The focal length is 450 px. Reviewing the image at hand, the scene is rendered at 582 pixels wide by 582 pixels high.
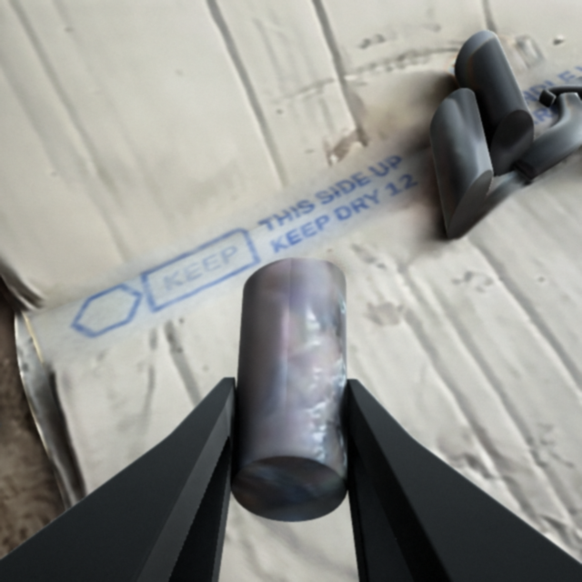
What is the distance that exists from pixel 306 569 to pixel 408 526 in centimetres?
12.7

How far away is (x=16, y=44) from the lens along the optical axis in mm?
190

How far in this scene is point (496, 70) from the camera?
0.21 meters

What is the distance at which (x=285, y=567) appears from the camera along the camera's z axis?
0.17 m

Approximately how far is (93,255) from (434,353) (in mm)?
160

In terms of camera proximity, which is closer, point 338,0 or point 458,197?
point 458,197

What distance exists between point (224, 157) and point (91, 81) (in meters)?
0.07

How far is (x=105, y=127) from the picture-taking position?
20.1 centimetres

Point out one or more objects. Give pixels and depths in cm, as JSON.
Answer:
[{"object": "curved dark grey bracket", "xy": [547, 153], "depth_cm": 21.0}, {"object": "short dark metal bar", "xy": [458, 198], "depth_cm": 19.1}]

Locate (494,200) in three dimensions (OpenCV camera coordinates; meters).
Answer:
(0.098, -0.044, 0.215)

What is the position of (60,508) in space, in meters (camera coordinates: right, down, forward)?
(-0.097, 0.091, 0.187)

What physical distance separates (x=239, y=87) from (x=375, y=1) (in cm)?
8.1

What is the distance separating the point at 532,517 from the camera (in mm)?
177

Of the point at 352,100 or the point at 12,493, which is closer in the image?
the point at 12,493

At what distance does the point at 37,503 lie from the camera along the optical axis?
0.19 m

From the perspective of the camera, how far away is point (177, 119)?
0.21 metres

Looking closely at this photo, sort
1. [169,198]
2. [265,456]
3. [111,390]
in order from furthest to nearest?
[169,198]
[111,390]
[265,456]

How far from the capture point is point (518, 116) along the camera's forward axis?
0.673ft
